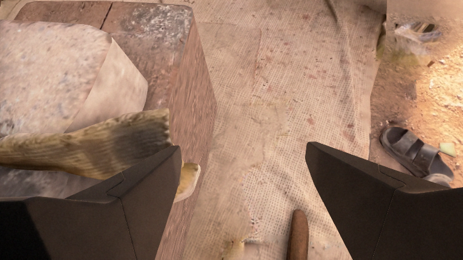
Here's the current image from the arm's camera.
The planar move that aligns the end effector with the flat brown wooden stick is 11.6 centimeters to the right and 28.0 centimeters down.
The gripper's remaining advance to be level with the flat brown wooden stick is 19.4 centimeters.
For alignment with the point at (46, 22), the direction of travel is left.
